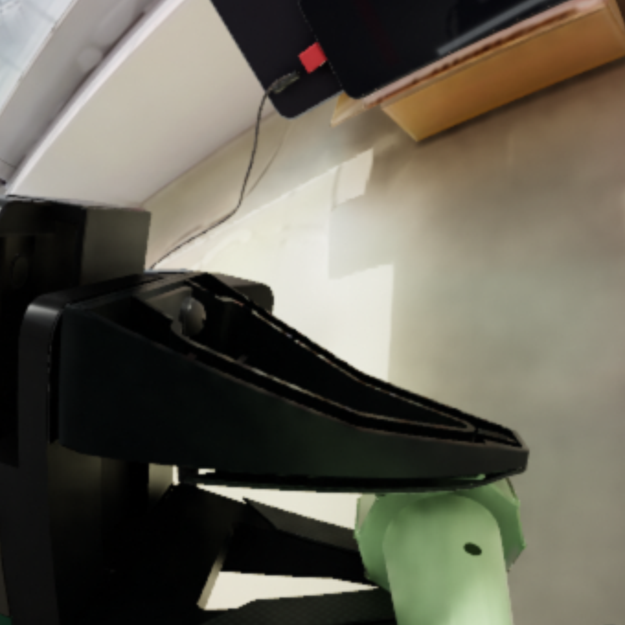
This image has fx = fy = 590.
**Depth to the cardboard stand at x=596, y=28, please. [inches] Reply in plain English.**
The depth of the cardboard stand at x=596, y=28 is 9.6 in.

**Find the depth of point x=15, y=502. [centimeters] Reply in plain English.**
Point x=15, y=502 is at a depth of 8.0 cm.

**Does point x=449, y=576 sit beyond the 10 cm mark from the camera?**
No.

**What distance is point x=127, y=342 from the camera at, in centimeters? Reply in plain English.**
In camera coordinates, point x=127, y=342 has a depth of 7.7 cm.

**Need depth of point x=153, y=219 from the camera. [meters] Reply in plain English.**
Point x=153, y=219 lies at roughly 0.652 m from the camera.

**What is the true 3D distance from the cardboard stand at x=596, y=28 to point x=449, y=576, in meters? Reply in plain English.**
A straight line from the cardboard stand at x=596, y=28 to point x=449, y=576 would be 0.272 m long.

